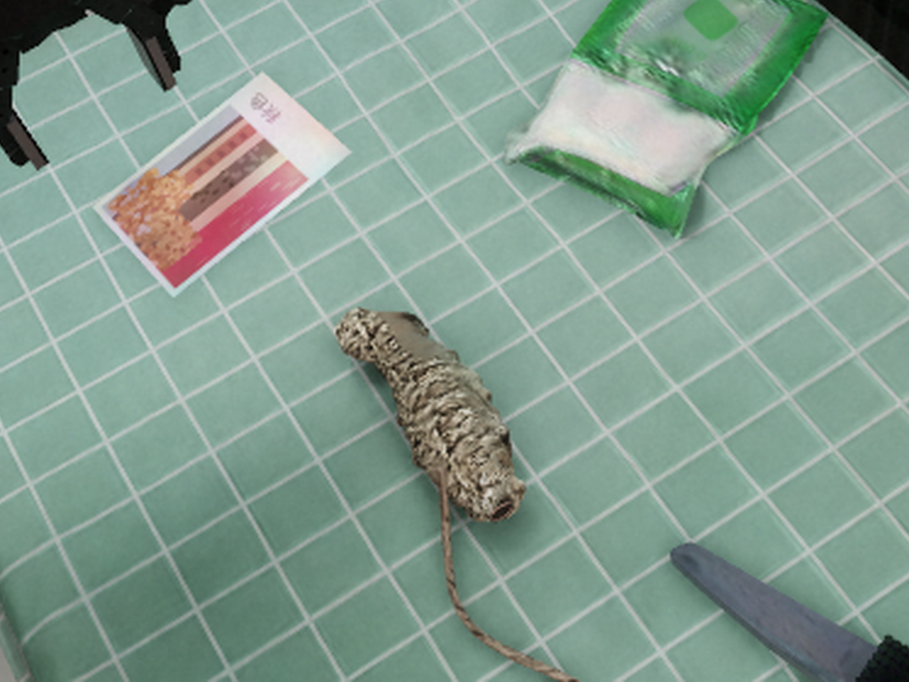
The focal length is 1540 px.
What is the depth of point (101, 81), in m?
1.025
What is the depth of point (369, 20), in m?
1.024
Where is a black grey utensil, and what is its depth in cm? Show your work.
Position in the image: (812, 644)
Endpoints: (793, 666), (818, 614)
Apparent size = √((818 - 793)² + (666 - 614)²) = 58 px
Real size ≈ 2.9 cm
Distance = focal length × real size / apparent size = 1540 × 2.9 / 58 = 77.0 cm
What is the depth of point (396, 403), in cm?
84.8
